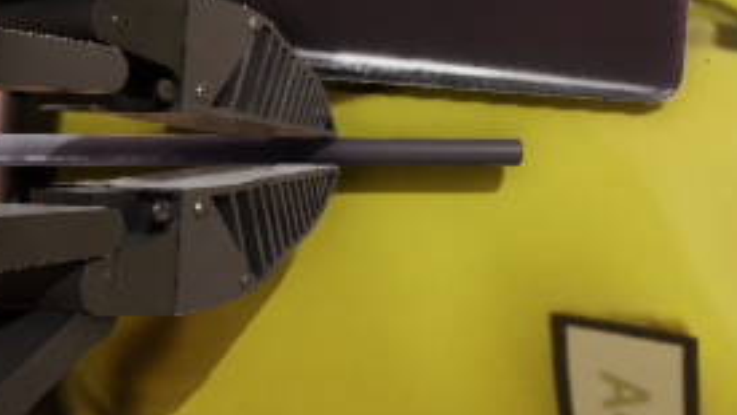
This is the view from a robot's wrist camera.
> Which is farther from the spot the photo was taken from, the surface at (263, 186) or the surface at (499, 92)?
surface at (499, 92)
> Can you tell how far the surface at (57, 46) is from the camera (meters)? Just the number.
0.108
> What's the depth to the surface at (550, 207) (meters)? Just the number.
0.201
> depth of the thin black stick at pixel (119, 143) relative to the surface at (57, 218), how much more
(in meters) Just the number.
0.083
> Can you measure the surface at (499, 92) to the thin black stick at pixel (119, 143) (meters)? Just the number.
0.100
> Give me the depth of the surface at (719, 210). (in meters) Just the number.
0.199
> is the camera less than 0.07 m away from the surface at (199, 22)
nope
